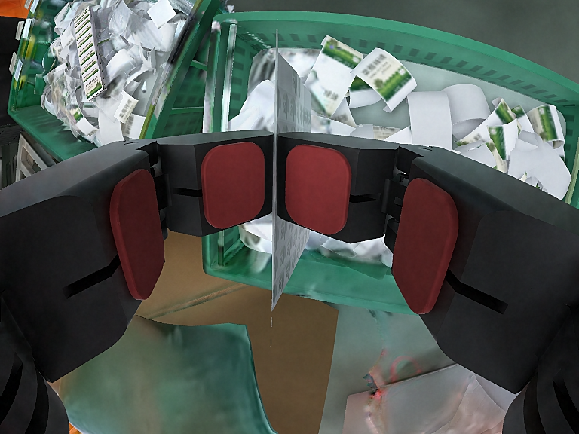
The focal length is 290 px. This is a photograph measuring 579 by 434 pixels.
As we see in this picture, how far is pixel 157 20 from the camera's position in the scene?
326 mm

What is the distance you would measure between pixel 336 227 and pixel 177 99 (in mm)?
425

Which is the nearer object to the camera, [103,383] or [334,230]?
[334,230]

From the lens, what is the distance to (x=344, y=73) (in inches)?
12.40

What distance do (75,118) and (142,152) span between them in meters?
0.586

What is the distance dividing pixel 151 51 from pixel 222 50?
0.168 metres

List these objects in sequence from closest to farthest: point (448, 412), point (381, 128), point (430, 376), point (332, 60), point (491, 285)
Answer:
point (491, 285)
point (332, 60)
point (381, 128)
point (448, 412)
point (430, 376)

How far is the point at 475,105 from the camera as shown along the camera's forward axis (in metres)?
0.292

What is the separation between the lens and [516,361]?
44 millimetres

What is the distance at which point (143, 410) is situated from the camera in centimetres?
20.6

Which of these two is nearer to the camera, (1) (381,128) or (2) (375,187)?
(2) (375,187)

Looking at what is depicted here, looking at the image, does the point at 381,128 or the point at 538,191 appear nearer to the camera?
the point at 538,191

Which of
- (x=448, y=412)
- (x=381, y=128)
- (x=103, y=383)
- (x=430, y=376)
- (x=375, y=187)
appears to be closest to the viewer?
(x=375, y=187)

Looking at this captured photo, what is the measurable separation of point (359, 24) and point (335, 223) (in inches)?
11.46

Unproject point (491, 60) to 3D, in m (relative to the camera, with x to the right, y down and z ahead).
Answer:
(0.257, -0.198, 0.261)

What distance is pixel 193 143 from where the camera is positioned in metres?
0.101

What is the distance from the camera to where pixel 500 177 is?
0.067m

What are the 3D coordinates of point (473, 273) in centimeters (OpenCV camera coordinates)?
(3.9, 1.2, 5.1)

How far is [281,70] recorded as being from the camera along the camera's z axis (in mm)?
146

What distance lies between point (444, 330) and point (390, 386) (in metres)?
0.875

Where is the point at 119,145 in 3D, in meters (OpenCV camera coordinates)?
(-0.066, -0.028, 0.096)

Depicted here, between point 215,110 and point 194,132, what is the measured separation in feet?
0.828

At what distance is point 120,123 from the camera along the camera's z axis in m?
0.457
